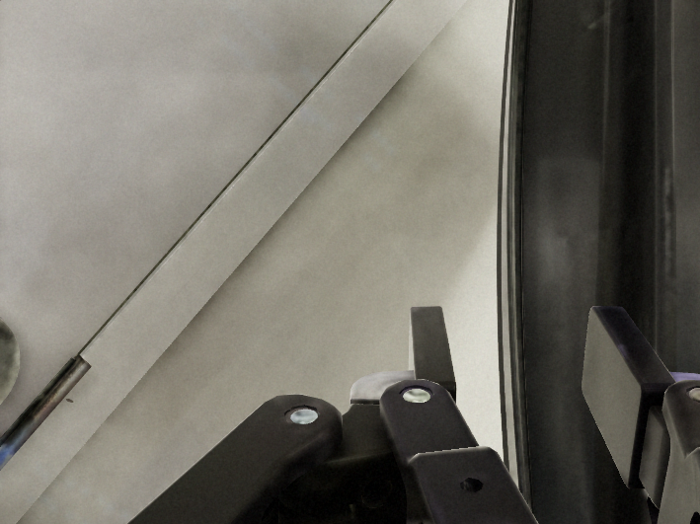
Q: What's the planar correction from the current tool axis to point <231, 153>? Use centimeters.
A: left 13; down 4
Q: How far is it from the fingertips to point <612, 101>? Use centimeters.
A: 12
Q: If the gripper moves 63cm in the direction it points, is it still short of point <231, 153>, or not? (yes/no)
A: no
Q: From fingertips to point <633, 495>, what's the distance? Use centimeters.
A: 7
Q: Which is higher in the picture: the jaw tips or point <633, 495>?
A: the jaw tips
